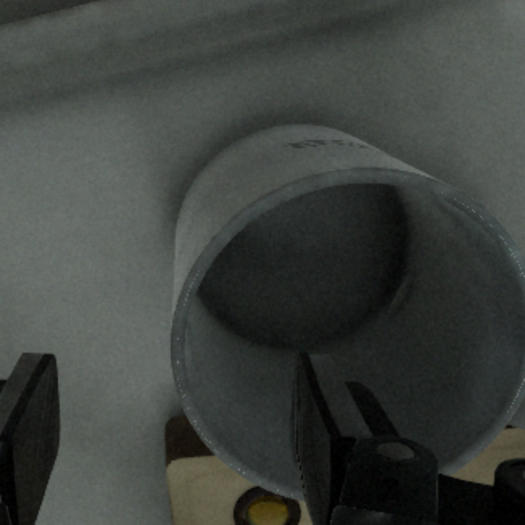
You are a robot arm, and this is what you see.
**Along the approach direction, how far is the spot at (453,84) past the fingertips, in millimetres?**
107 millimetres.

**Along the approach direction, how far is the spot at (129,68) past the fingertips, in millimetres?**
103 millimetres.

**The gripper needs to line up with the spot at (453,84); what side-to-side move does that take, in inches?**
4 inches to the right.

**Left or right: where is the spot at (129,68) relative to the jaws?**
Left.

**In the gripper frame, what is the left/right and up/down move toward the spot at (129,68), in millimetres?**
15 millimetres to the left; 64 millimetres up.

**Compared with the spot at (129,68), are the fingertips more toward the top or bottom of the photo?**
Bottom.

